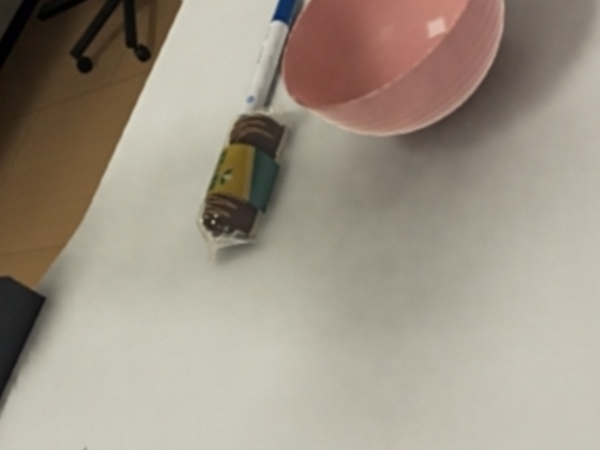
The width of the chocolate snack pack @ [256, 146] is 4 centimeters.
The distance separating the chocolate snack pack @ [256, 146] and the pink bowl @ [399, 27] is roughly 13 centimeters.
